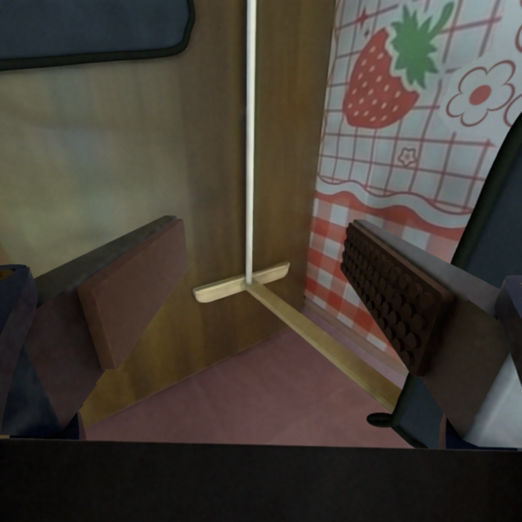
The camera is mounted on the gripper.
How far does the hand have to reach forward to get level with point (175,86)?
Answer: 11 inches.
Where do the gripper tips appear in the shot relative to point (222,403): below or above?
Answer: In the shot, the gripper tips are above point (222,403).
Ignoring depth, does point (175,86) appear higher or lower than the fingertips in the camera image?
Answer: Point (175,86) is higher in the camera image.
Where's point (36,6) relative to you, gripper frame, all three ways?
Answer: I'd say 8 inches left, 6 inches up and 8 inches forward.
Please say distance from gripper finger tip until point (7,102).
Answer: Around 13 inches, I'd say.
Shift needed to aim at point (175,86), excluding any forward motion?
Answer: 5 inches left and 5 inches up, roughly.
